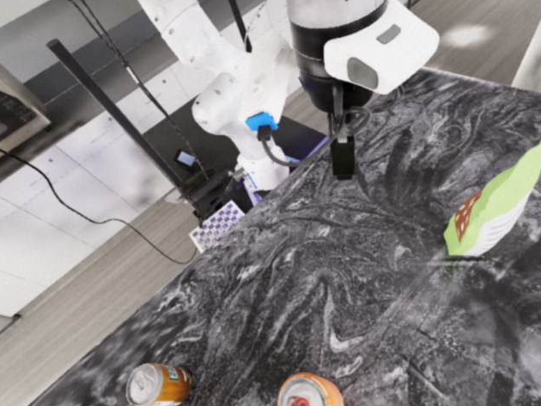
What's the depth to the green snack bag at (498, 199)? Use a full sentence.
In this image, the depth of the green snack bag at (498, 199) is roughly 0.349 m.
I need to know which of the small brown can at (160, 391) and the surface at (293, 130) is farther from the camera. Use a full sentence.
Between the small brown can at (160, 391) and the surface at (293, 130), the object deeper in the scene is the surface at (293, 130).
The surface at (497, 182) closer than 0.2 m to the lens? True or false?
False.
